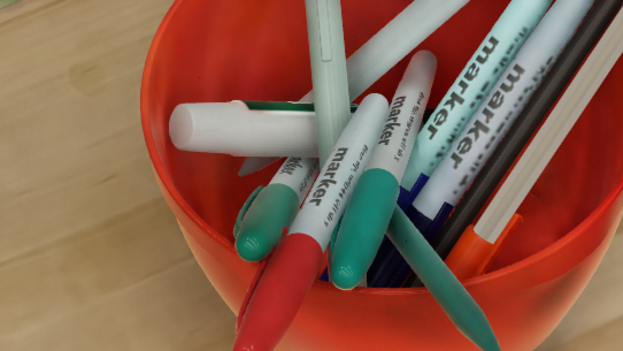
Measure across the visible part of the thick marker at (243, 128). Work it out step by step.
True size ≈ 1.6 cm
Opposite edges: (243, 156), (244, 100)
Apparent size = sqrt((244 - 243)^2 + (156 - 100)^2) = 56 px
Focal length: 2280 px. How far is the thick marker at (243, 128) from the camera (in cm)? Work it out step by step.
Depth = focal length * true size / apparent size = 2280 * 1.6 / 56 = 65.1 cm
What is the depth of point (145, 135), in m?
0.61
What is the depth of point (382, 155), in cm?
62.4
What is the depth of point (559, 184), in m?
0.69
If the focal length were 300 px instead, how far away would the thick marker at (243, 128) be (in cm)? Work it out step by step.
Depth = focal length * true size / apparent size = 300 * 1.6 / 56 = 8.6 cm
